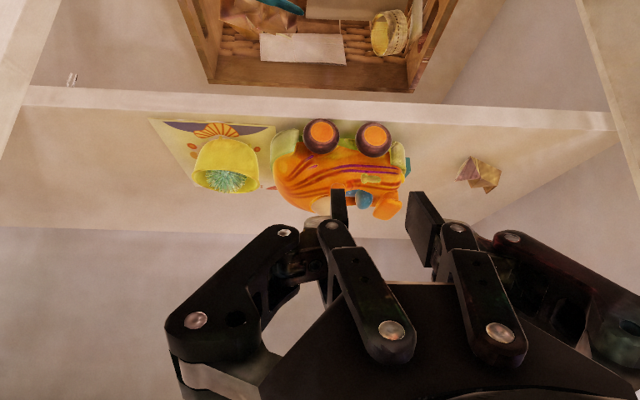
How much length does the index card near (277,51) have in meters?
0.121 m

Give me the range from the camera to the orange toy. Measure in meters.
0.267 m

